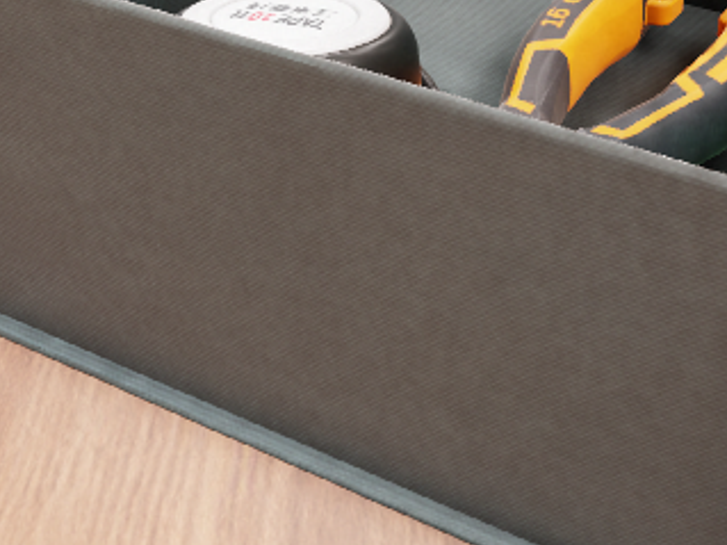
pixel (377, 96) depth value:
9 inches
pixel (616, 336) depth:
9 inches
depth of pixel (422, 345):
10 inches
camera-to-pixel (595, 470) distance:
10 inches
pixel (377, 96) → pixel (616, 336) length:
2 inches
lens-to-pixel (418, 249) distance:
10 inches
